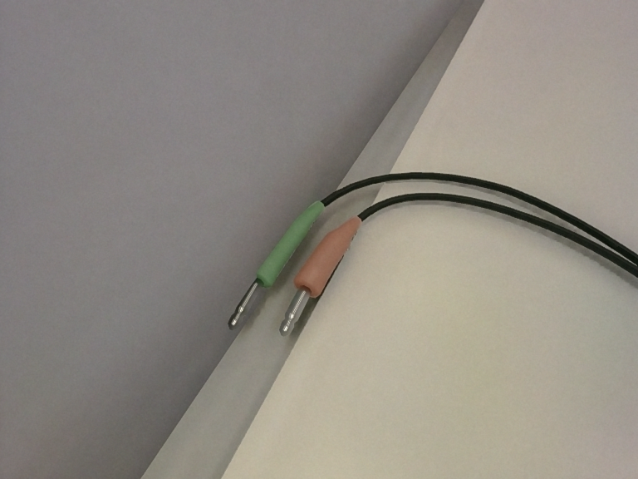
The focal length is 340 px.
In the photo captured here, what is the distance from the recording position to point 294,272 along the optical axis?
4.08 inches

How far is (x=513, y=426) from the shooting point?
0.235ft

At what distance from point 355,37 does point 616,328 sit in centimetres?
9.9

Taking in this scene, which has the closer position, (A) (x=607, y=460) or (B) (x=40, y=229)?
(B) (x=40, y=229)

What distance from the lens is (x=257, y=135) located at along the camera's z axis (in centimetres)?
6.5

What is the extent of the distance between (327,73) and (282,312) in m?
0.06

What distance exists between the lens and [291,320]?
80 millimetres

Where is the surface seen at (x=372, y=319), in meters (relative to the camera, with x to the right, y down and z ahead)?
(0.013, 0.020, 0.086)

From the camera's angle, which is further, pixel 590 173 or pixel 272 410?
pixel 590 173

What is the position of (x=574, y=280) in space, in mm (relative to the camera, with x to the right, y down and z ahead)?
(69, 11, 94)

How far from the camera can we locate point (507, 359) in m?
0.08

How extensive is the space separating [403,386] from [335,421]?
0.055ft

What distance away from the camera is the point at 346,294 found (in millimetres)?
91

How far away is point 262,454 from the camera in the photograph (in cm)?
6.8

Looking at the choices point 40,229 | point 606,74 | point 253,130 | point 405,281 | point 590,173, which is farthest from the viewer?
point 606,74

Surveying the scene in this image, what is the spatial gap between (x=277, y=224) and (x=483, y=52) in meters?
0.16

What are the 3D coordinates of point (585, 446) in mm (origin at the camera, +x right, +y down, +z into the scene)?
(54, 42, 69)

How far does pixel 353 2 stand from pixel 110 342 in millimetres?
87

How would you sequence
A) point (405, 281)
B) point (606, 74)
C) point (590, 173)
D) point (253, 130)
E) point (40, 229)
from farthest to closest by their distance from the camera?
point (606, 74) > point (590, 173) > point (405, 281) > point (253, 130) > point (40, 229)

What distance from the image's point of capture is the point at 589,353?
8.1cm

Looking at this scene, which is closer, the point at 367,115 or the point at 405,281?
the point at 405,281

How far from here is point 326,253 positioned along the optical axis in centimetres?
9.0

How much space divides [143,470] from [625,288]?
4.93 inches
